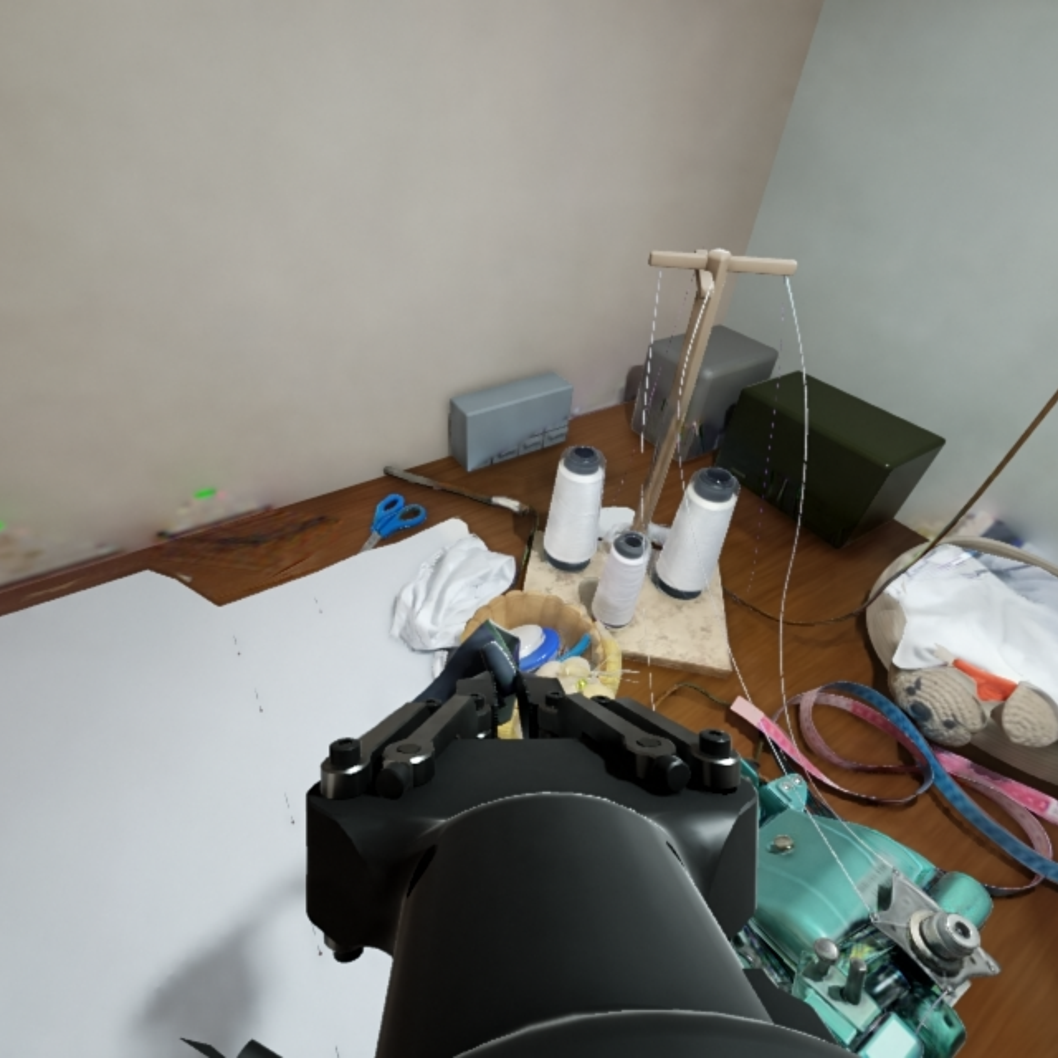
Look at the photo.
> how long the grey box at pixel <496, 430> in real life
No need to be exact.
around 21 centimeters
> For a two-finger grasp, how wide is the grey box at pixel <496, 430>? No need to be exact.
around 12 centimeters
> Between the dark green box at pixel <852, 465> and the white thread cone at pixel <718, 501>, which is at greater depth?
the dark green box
